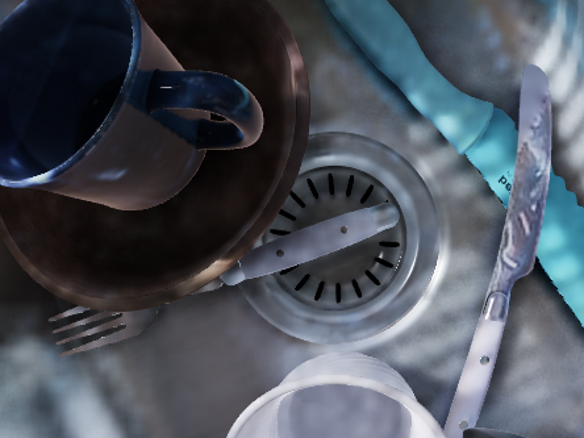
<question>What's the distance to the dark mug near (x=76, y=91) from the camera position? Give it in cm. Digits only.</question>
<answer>20.1</answer>
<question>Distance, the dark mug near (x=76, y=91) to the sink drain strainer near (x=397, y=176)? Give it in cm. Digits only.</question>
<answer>18.1</answer>
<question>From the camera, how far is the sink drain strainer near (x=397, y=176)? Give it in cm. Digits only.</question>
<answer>21.2</answer>
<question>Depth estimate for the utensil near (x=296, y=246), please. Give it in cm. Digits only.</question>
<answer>21.0</answer>
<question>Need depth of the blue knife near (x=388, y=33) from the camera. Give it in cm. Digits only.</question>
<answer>19.9</answer>
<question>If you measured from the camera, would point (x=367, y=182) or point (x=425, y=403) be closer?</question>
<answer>point (x=425, y=403)</answer>
